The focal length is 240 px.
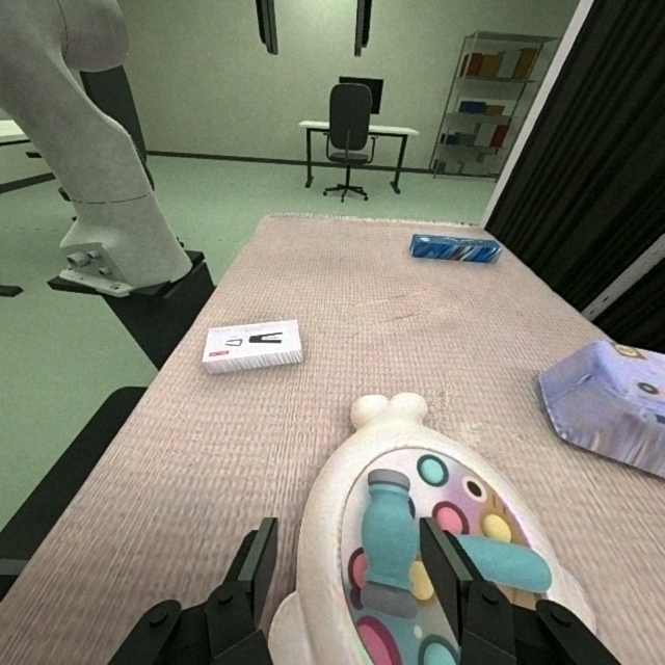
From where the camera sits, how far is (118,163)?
341 mm

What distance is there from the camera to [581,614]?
16.7 centimetres

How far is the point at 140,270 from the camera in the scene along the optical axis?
0.419 meters

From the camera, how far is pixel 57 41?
264mm

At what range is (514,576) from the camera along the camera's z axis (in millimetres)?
147

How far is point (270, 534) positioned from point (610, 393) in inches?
13.01

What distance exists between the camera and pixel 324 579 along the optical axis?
0.157 metres

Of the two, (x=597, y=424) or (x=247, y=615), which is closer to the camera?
(x=247, y=615)

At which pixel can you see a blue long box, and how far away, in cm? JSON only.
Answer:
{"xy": [491, 250], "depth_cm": 57.7}

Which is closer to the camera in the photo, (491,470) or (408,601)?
(408,601)

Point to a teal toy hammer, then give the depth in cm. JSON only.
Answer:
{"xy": [390, 491], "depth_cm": 16.3}

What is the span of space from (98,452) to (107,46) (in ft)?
3.224

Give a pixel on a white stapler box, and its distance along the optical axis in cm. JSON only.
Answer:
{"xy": [267, 345], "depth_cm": 32.8}

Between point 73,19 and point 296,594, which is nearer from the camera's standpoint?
point 296,594

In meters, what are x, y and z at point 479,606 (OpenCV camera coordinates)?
(0.048, 0.090, 0.078)

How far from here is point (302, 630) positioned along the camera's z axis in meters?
0.154

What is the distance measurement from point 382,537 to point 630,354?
33.1 centimetres

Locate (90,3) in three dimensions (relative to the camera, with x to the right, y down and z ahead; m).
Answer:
(-0.287, -0.391, 0.283)

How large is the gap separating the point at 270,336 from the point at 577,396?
0.376m

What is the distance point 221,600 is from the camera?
7.9cm
